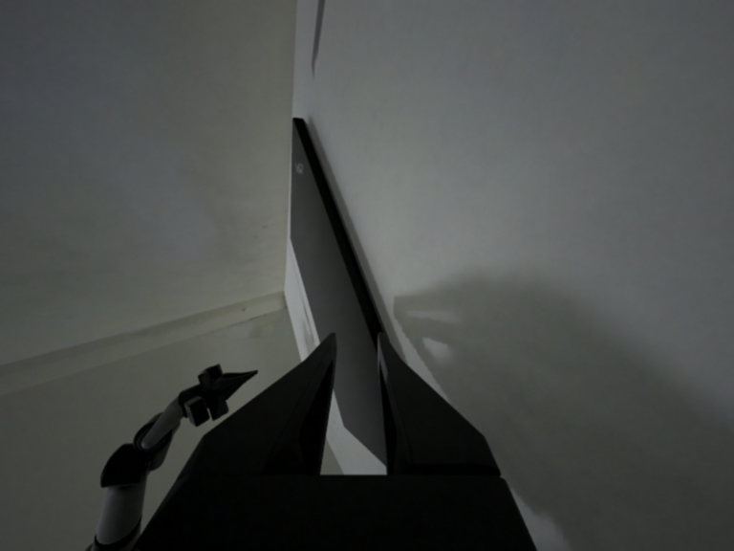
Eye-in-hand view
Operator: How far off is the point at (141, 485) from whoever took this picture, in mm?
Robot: 424
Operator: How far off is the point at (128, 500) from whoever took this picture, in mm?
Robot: 408
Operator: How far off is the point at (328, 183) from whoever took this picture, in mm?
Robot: 184
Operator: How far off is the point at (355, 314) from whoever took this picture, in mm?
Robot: 159
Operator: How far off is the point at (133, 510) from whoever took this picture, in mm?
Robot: 420
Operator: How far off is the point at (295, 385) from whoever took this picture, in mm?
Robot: 72
